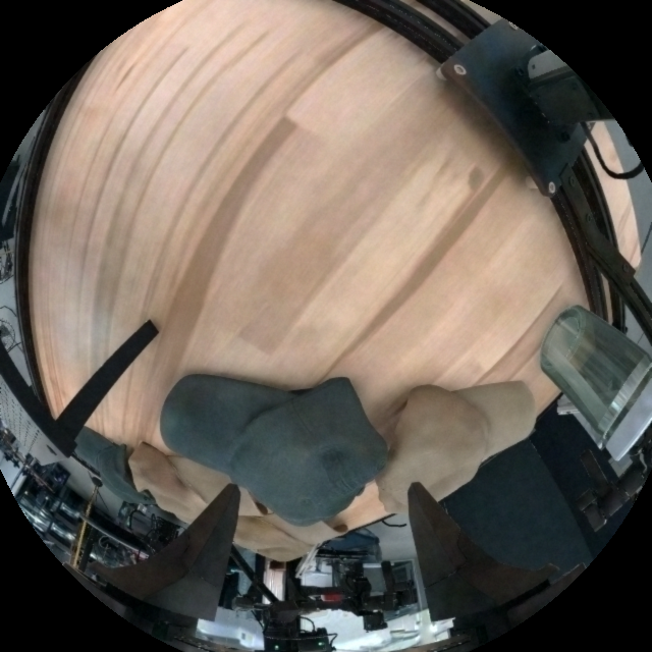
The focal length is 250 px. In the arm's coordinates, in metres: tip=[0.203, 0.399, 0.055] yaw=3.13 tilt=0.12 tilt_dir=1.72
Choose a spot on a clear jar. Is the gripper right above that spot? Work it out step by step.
Clear jar: at (578, 369)
Where the gripper would land: (320, 359)
Offset right in the image ~ 0.240 m
Offset up in the image ~ 0.013 m, after correcting for the viewing angle (in raw pixels, the point is below the landing spot)
Image right, in the arm's axes = (cos(yaw), sin(yaw)) = (cos(3.13), sin(3.13)) = (-1.000, 0.012)
Image up, in the arm's axes = (-sin(yaw), cos(yaw)) = (-0.012, -1.000)
Move = offset right * image right + offset up * image up = 0.240 * (-1.000, 0.012) + 0.013 * (-0.012, -1.000) = (-0.240, -0.010) m
Goal = tip + move = (0.203, 0.399) + (-0.240, -0.010) = (-0.037, 0.389) m
Distance to move = sqrt((-0.240)**2 + (-0.010)**2) = 0.240 m
Lined up (within 0.02 m)? 0.240 >= 0.02, so no
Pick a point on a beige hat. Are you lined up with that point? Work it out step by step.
Beige hat: at (429, 430)
Where the gripper would land: (320, 359)
Offset right in the image ~ 0.086 m
Offset up in the image ~ -0.040 m
Image right, in the arm's axes = (cos(yaw), sin(yaw)) = (cos(3.13), sin(3.13)) = (-1.000, 0.012)
Image up, in the arm's axes = (-sin(yaw), cos(yaw)) = (-0.012, -1.000)
Move = offset right * image right + offset up * image up = 0.086 * (-1.000, 0.012) + (-0.040) * (-0.012, -1.000) = (-0.086, 0.041) m
Goal = tip + move = (0.203, 0.399) + (-0.086, 0.041) = (0.117, 0.440) m
Distance to move = sqrt((-0.086)**2 + 0.041**2) = 0.095 m
Lined up (within 0.02 m)? 0.095 >= 0.02, so no
